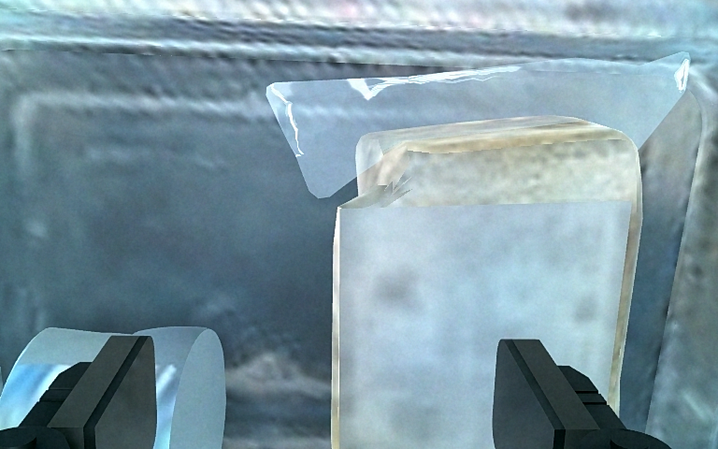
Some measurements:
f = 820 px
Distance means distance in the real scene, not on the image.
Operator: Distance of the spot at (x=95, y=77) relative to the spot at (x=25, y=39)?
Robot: 0.8 inches
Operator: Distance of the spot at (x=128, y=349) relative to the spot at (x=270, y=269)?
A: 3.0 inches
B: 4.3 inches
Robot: B: 4.3 inches
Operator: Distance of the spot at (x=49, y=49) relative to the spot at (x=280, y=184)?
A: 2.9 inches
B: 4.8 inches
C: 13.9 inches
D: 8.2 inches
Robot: A: 2.9 inches
